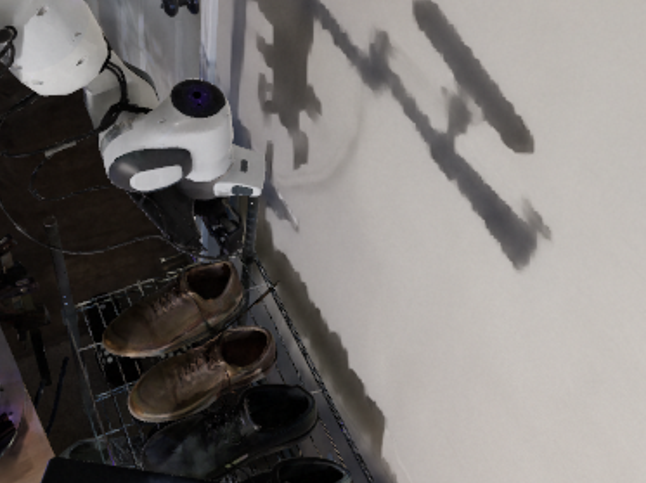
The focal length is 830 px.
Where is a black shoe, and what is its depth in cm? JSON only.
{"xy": [253, 430], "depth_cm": 137.5}
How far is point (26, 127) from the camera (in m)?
2.667
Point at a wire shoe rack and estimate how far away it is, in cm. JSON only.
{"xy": [70, 310], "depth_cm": 157.6}
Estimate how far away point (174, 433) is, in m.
1.380
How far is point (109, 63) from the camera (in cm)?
105.4
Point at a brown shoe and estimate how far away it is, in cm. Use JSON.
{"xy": [201, 288], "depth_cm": 160.7}
